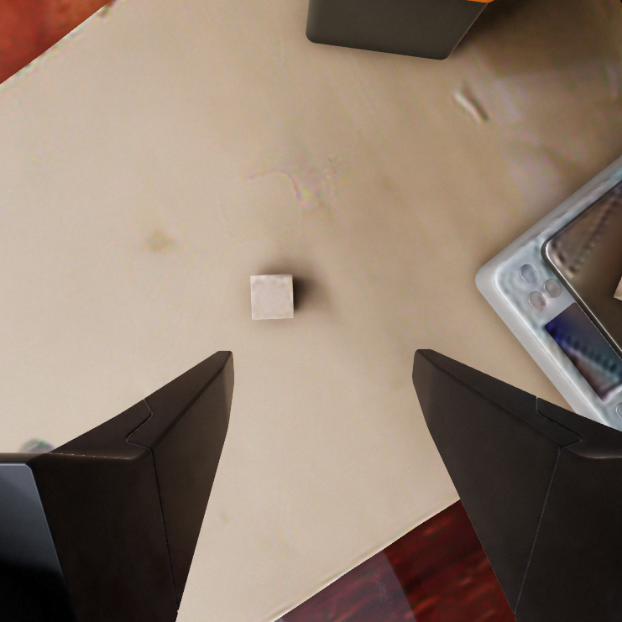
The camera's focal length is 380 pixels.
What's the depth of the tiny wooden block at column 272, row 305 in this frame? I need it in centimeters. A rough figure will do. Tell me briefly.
Around 16 centimetres.
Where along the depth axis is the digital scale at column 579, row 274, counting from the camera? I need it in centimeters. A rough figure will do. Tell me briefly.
Its depth is about 17 centimetres.
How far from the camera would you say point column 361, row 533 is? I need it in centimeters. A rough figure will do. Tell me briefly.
It's roughly 19 centimetres from the lens.
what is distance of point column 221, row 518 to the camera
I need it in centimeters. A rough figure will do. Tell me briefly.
Maybe 19 centimetres.
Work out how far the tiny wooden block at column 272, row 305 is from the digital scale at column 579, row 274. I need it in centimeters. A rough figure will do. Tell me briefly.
Roughly 13 centimetres in a straight line.
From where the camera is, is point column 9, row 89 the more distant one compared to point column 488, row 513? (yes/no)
Yes
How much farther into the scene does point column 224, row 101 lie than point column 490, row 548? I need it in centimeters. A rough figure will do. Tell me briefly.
Close to 9 centimetres.
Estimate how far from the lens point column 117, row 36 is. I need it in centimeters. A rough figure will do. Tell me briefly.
Roughly 16 centimetres from the viewpoint.
